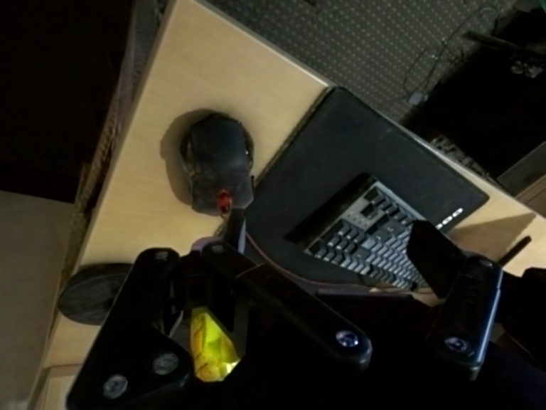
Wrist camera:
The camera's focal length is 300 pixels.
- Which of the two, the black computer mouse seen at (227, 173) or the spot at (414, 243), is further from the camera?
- The black computer mouse seen at (227, 173)
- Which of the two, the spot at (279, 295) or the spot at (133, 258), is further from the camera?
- The spot at (133, 258)
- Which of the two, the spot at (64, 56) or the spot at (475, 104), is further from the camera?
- The spot at (475, 104)
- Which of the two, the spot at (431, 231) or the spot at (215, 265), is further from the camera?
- The spot at (431, 231)
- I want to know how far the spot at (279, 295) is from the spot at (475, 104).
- Approx. 144.8 cm
